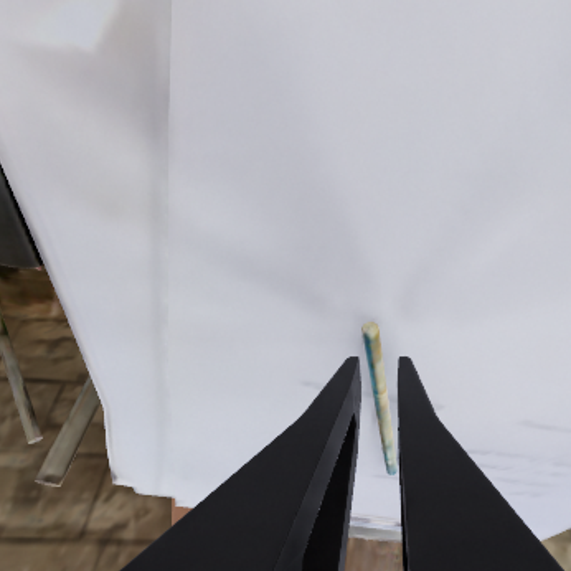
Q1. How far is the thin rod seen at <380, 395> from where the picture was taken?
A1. 154 millimetres

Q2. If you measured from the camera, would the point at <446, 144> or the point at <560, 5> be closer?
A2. The point at <560, 5>

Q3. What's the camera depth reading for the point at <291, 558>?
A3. 67 millimetres

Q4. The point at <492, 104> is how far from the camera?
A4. 79 millimetres

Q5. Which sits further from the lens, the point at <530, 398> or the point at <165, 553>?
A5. The point at <530, 398>

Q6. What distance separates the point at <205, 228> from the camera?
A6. 119 millimetres

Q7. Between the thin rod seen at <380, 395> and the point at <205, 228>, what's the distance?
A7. 80 millimetres

